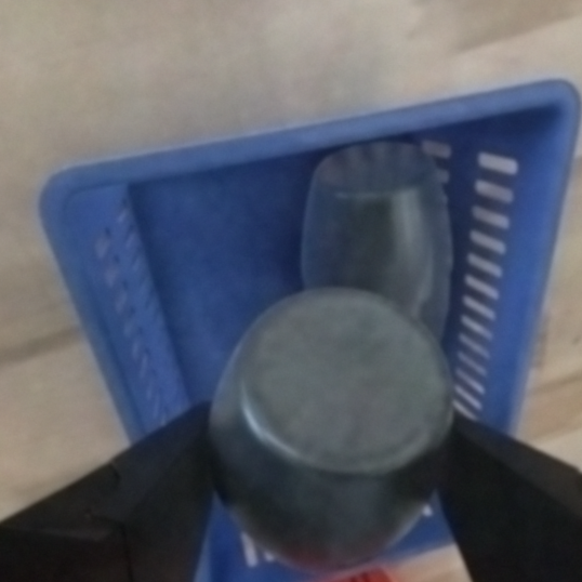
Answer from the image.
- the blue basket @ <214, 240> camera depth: 6 in
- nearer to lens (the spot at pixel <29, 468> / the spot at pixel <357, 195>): The spot at pixel <357, 195>
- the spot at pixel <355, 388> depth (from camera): 3 in
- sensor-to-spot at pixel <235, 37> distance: 6 in
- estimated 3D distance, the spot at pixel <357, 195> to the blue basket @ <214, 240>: 2 in
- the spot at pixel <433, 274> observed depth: 5 in
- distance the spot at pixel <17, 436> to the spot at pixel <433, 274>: 6 in
